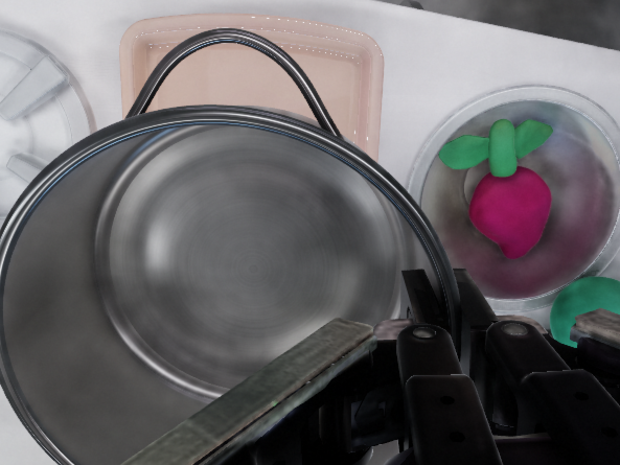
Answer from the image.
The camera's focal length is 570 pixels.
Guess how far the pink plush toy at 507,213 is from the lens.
16.0 in.
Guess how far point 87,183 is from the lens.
6.7 in.
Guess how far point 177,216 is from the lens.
7.6 in.
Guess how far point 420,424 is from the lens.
3.5 in.
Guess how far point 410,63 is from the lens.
14.3 in.
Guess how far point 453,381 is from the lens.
3.9 in.
